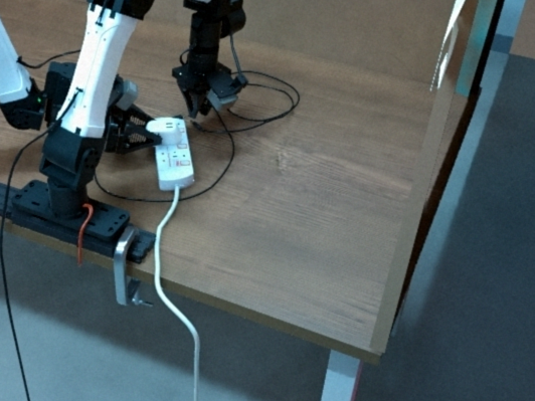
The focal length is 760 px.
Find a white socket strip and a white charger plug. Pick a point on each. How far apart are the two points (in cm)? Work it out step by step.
White socket strip: pixel (171, 175), depth ≈ 137.4 cm
White charger plug: pixel (172, 132), depth ≈ 142.4 cm
Gap across the image ≈ 8.4 cm
Depth gap = 142.4 - 137.4 = 5.0 cm
Total distance = √(gap across the image² + depth gap²) = √(8.4² + 5.0²) = 9.8 cm
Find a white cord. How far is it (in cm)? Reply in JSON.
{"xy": [159, 233], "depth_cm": 128.4}
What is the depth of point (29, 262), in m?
2.342
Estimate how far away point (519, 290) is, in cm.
229.9
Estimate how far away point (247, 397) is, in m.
1.980
